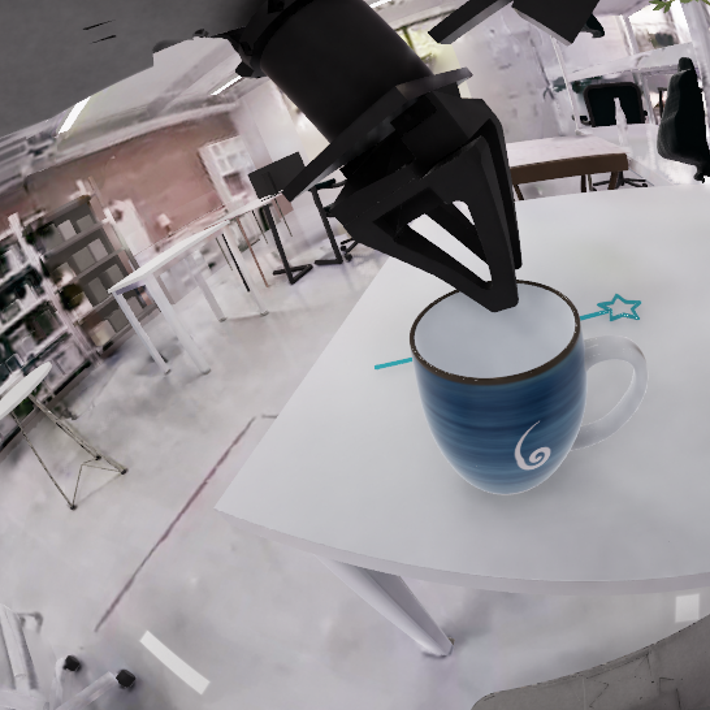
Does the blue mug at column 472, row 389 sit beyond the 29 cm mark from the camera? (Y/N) N.
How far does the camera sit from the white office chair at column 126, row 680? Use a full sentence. The white office chair at column 126, row 680 appears at a camera distance of 63.4 cm.
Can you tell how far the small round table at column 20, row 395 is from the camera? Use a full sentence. The small round table at column 20, row 395 sits 114.4 cm from the camera.
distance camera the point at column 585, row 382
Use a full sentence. The distance between the lens and the point at column 585, row 382 is 13.7 cm.
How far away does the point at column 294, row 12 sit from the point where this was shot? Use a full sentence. The picture puts the point at column 294, row 12 at a depth of 9.6 cm.
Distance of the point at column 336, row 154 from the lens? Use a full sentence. The depth at the point at column 336, row 154 is 11.0 cm.
